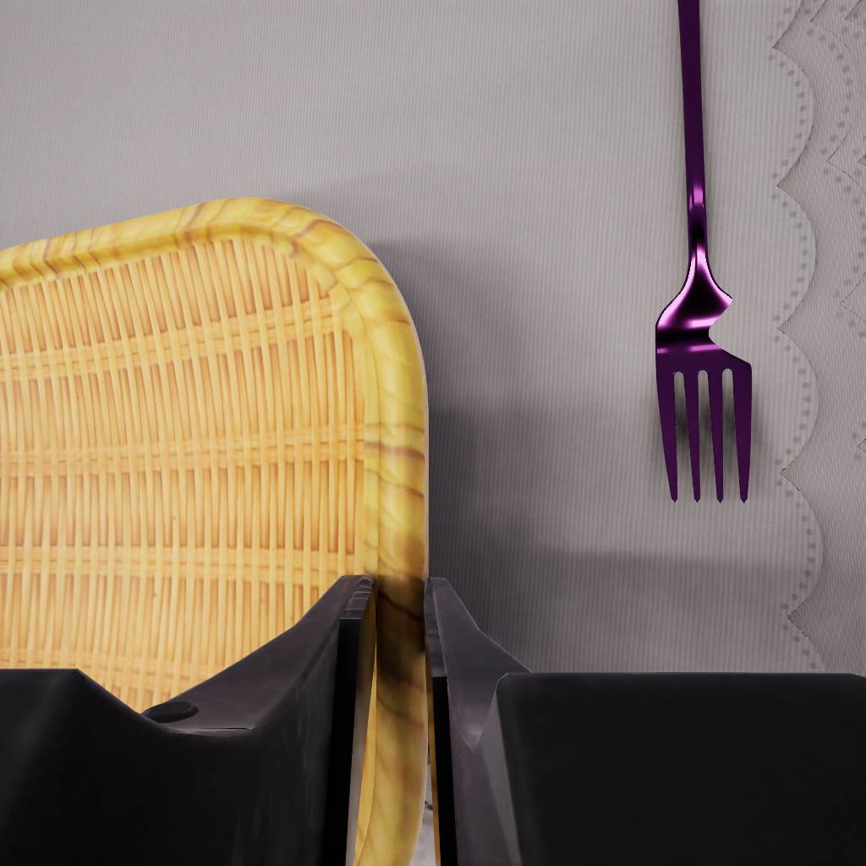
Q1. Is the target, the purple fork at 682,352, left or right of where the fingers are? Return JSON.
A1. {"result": "right"}

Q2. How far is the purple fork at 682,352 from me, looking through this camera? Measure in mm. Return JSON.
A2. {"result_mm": 177}

